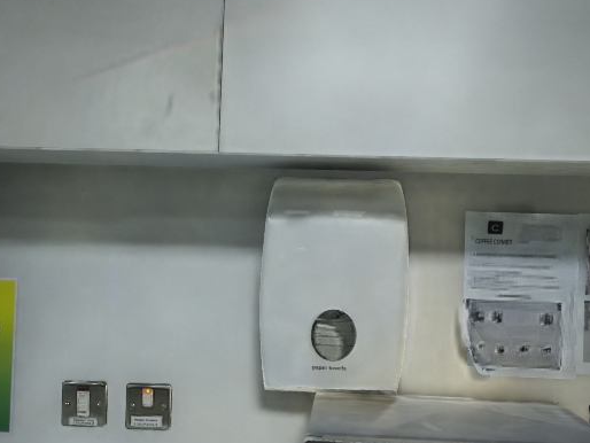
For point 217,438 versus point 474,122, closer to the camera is point 474,122.
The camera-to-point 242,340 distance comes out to 107.5 cm.
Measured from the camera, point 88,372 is 109.0 cm away.
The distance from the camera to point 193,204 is 109.6 cm.
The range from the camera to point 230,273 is 108.4 cm.
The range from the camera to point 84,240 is 110.6 cm.
